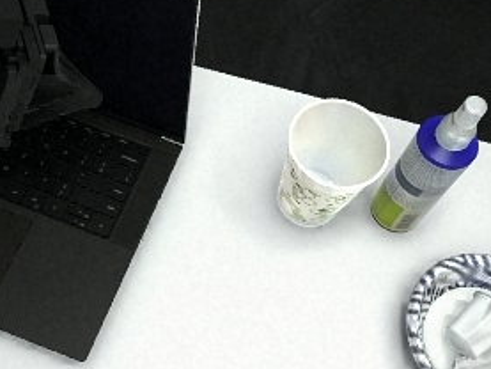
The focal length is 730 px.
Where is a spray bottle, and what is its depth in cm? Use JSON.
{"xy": [435, 162], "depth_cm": 58.9}
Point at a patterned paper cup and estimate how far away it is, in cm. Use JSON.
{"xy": [330, 141], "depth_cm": 67.8}
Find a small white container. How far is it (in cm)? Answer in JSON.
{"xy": [486, 327], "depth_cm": 62.7}
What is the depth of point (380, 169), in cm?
60.8
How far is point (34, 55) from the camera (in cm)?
47.7
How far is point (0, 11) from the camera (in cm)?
42.0
